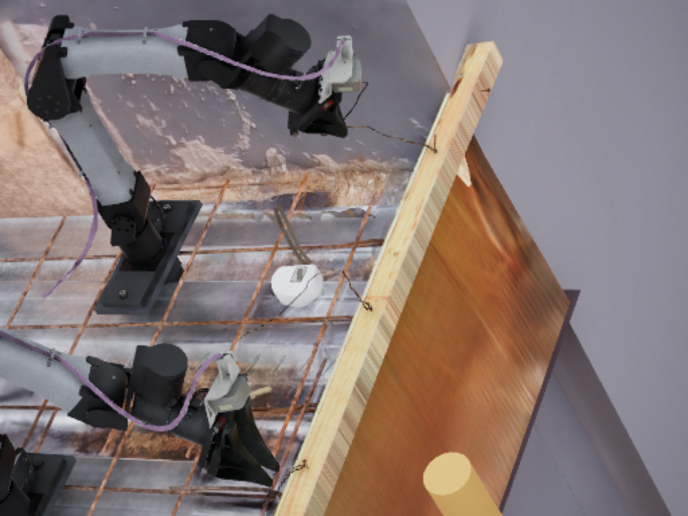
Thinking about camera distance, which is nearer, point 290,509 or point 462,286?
point 290,509

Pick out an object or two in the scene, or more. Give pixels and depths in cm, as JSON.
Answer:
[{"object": "orange-brown wooden board", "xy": [476, 350], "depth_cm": 354.5}]

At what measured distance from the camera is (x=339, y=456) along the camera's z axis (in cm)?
314.4

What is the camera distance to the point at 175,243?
3617 mm

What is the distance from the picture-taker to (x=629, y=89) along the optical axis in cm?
423.8

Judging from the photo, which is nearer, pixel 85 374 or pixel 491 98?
pixel 85 374

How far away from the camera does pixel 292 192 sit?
12.135 feet

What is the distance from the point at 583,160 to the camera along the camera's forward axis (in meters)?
3.991

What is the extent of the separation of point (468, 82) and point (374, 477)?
625 mm

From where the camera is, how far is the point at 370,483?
328.6cm

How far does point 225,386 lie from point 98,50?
1.808 ft

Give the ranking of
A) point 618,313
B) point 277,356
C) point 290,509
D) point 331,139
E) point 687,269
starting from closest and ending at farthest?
point 290,509
point 277,356
point 331,139
point 618,313
point 687,269

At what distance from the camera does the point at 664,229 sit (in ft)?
14.240

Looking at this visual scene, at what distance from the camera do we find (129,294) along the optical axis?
356.3 cm

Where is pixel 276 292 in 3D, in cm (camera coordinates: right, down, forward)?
(-10.1, 5.1, 346.1)

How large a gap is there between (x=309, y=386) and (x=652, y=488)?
99.6cm

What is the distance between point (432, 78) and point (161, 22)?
427 mm

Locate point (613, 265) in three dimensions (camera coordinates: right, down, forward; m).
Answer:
(0.473, 0.013, 4.076)
